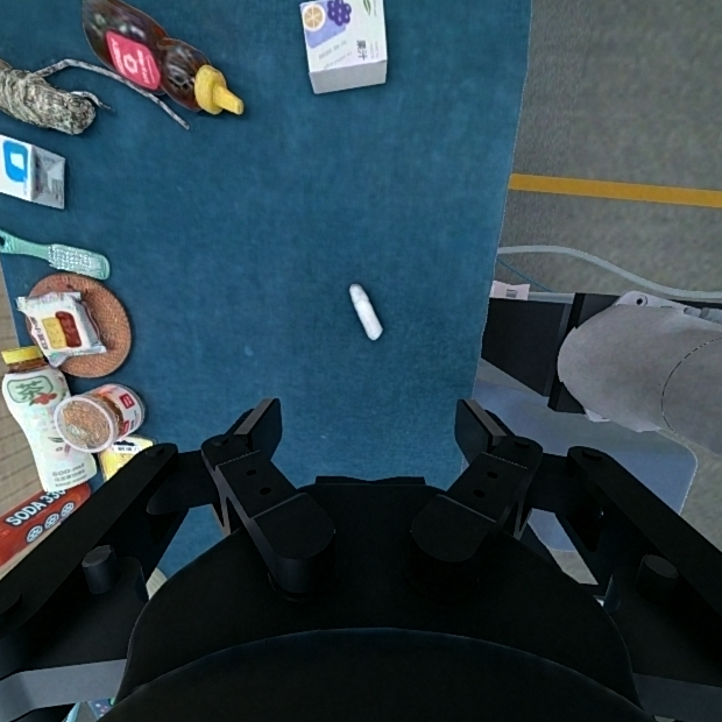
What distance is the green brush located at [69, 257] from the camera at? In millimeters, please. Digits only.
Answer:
405
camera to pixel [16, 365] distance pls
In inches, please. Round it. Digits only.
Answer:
16
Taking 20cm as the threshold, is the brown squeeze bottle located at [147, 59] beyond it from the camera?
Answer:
Yep
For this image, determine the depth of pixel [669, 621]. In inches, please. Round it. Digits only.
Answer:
2
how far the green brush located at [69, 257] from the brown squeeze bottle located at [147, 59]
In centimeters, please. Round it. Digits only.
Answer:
26
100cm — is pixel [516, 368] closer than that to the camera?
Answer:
Yep
